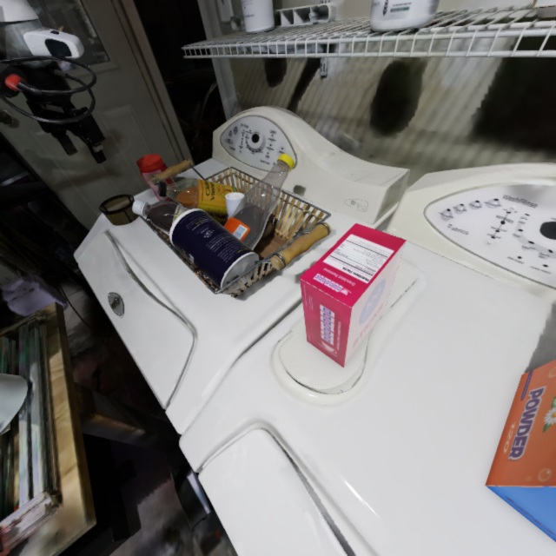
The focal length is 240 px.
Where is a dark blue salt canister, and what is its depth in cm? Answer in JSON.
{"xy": [188, 234], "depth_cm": 39.8}
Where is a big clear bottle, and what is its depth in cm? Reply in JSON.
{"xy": [247, 213], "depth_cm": 47.3}
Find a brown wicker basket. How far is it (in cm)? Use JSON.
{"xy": [268, 251], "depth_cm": 53.4}
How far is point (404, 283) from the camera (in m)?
0.429
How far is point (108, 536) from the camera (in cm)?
79.9
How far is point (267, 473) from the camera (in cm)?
31.4
